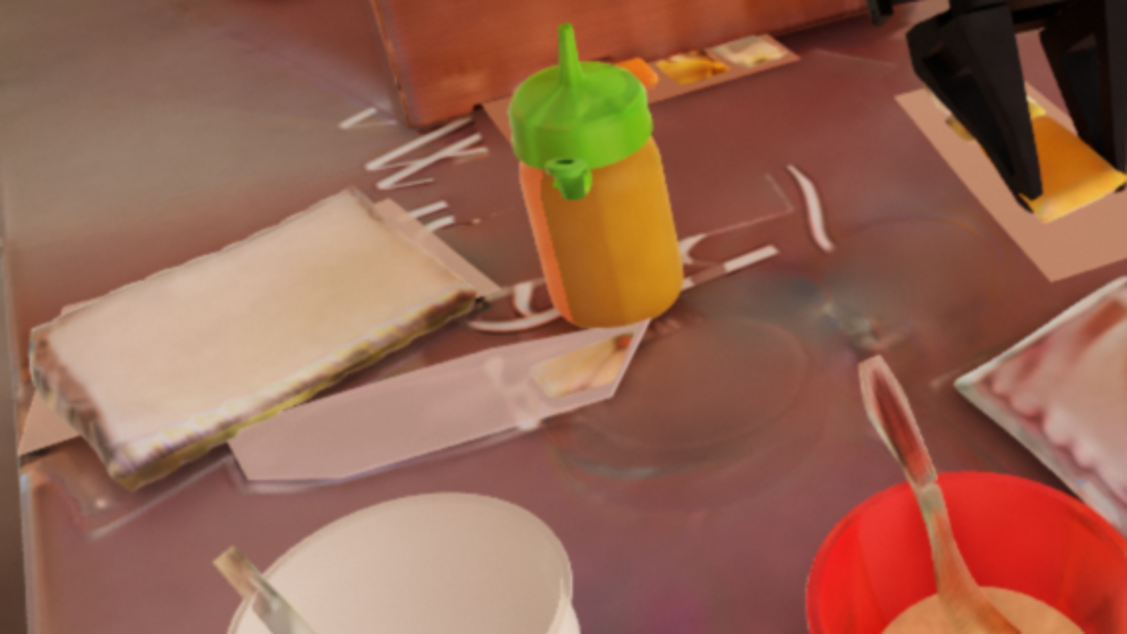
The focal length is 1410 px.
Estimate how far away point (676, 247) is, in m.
0.645
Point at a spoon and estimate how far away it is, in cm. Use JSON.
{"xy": [906, 441], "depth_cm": 46.9}
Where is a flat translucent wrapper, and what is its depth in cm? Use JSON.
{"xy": [567, 372], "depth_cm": 60.5}
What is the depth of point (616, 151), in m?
0.596
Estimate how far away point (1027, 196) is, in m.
0.524
